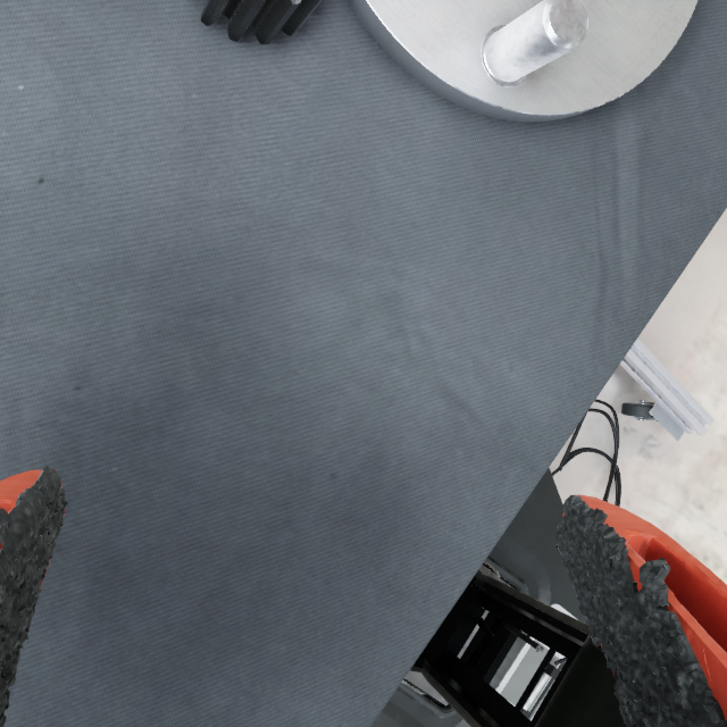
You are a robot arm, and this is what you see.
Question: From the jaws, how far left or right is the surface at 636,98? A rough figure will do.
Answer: right: 11 cm

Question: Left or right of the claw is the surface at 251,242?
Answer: left

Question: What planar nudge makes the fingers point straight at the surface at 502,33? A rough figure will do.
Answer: right: 6 cm, up: 7 cm

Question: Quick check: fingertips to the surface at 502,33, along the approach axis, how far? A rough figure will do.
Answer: approx. 13 cm

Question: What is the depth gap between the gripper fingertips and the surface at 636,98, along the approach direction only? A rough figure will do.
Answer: approx. 16 cm

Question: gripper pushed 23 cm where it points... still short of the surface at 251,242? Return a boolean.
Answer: false

